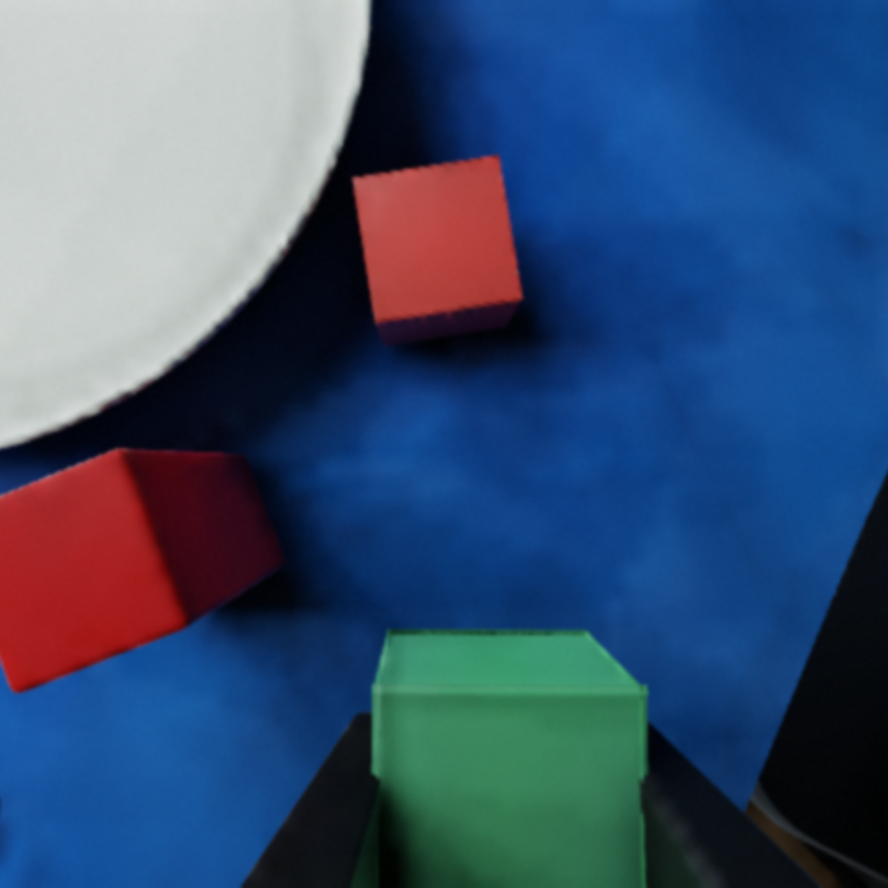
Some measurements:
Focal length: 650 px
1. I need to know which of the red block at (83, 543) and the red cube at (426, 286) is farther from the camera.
red cube
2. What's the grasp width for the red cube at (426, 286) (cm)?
3.0
